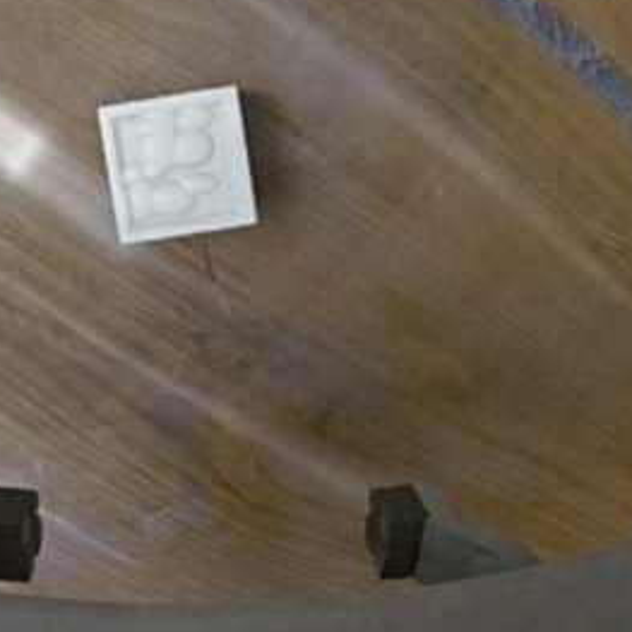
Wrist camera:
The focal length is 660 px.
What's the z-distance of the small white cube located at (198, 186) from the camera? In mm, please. 240 millimeters from the camera.
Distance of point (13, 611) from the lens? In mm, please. That's 91 millimeters.
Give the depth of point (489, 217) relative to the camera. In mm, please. Point (489, 217) sits about 329 millimeters away.
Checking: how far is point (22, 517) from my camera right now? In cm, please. I'd say 12.9 centimeters.
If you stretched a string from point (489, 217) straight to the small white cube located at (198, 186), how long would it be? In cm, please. It comes to 16.1 centimeters.
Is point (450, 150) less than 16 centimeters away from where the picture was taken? no
